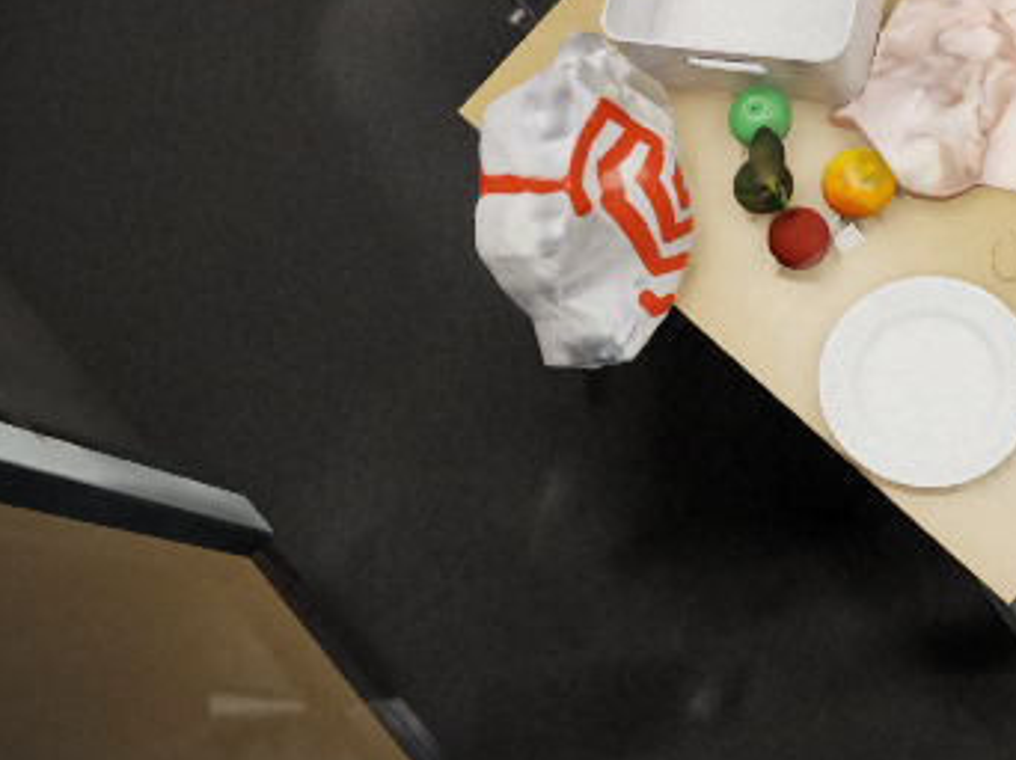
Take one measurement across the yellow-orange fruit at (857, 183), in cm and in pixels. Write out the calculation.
Real size ≈ 8.3 cm
Opposite edges: (841, 151), (874, 216)
Size in the image = √((874 − 841)² + (216 − 151)²) = 73 px
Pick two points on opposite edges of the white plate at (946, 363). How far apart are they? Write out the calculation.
Real size ≈ 23.4 cm
Opposite edges: (928, 276), (928, 486)
Size in the image = 486 − 276 = 210 px
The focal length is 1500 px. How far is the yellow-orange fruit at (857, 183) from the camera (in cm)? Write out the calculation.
Depth = focal length × real size ÷ size in the image = 1500 × 8.3 ÷ 73 = 170.5 cm
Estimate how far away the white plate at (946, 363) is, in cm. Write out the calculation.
Depth = focal length × real size ÷ size in the image = 1500 × 23.4 ÷ 210 = 167.1 cm
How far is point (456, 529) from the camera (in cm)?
285.0
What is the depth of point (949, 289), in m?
1.66
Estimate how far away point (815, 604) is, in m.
2.60
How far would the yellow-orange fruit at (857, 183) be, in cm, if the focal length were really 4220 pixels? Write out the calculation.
Depth = focal length × real size ÷ size in the image = 4220 × 8.3 ÷ 73 = 479.8 cm
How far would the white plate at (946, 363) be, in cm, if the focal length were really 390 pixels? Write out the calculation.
Depth = focal length × real size ÷ size in the image = 390 × 23.4 ÷ 210 = 43.5 cm
